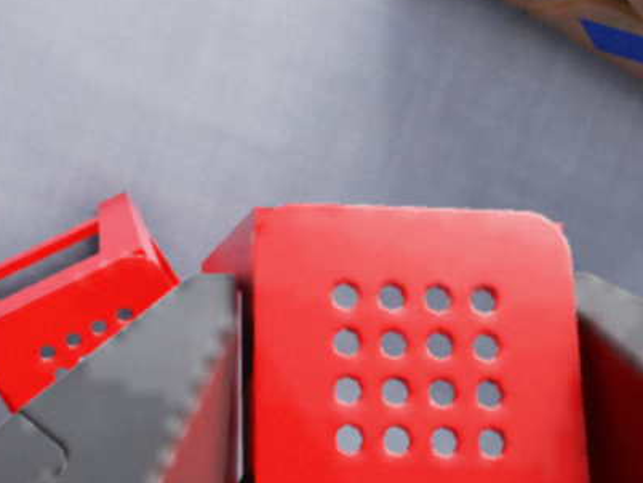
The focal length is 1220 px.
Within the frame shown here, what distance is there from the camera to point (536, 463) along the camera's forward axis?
0.09 meters

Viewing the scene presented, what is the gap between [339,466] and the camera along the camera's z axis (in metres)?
0.09

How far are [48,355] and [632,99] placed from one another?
0.384ft

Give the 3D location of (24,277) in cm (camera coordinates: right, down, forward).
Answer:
(-5.0, 0.6, 20.3)

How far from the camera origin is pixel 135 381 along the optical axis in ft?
0.26

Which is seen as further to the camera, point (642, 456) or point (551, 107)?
point (551, 107)

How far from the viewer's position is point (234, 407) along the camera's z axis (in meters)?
0.10

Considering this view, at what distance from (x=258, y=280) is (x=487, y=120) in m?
0.14

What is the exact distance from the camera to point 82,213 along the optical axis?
205 mm

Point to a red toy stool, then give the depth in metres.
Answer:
(531, 282), 0.094 metres

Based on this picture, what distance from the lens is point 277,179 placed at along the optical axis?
214mm

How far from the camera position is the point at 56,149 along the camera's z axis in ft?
0.67

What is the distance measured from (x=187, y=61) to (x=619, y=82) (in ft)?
0.27

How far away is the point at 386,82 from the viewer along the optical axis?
0.22m

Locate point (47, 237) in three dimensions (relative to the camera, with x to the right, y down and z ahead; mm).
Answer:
(-46, -1, 204)

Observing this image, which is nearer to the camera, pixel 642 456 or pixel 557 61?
pixel 642 456

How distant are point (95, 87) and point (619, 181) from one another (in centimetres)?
9.9
